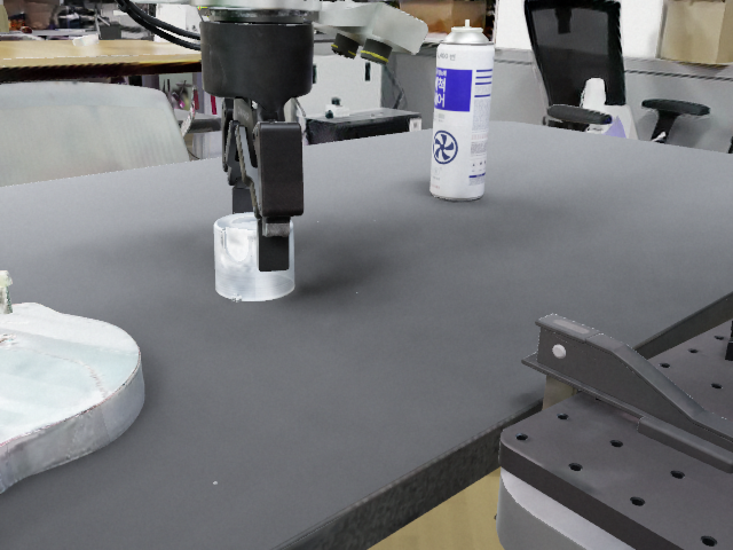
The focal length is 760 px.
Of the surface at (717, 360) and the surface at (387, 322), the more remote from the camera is the surface at (387, 322).
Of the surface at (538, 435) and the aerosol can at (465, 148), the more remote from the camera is the aerosol can at (465, 148).
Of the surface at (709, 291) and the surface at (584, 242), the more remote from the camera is the surface at (584, 242).
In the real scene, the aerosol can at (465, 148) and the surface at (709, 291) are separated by 312 millimetres, point to point.
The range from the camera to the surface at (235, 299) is 548 millimetres.
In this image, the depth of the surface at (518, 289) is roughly 583 millimetres.
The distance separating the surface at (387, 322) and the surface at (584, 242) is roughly 272 millimetres.
